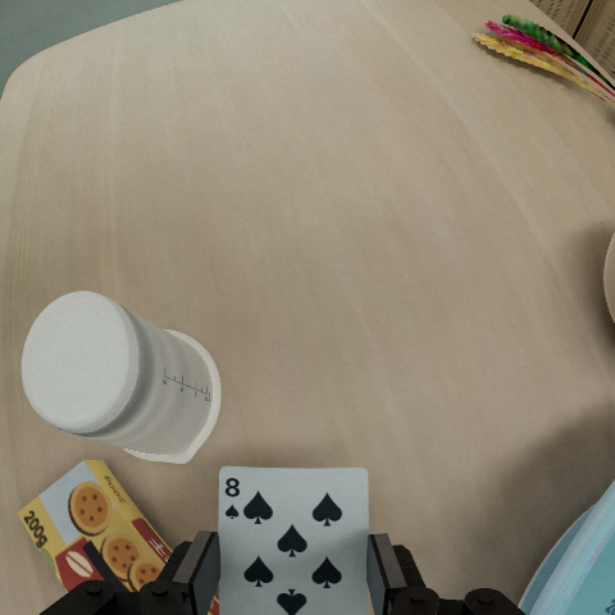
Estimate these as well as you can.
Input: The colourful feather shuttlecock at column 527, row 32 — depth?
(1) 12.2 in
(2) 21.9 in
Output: (1)
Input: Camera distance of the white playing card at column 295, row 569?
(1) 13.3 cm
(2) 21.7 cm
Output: (1)
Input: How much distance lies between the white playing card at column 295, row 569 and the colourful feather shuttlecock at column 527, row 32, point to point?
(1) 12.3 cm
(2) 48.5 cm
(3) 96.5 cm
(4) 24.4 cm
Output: (2)
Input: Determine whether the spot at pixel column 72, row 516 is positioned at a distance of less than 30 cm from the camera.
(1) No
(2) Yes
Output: (2)
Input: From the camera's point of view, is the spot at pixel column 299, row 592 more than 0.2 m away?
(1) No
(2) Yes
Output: (1)
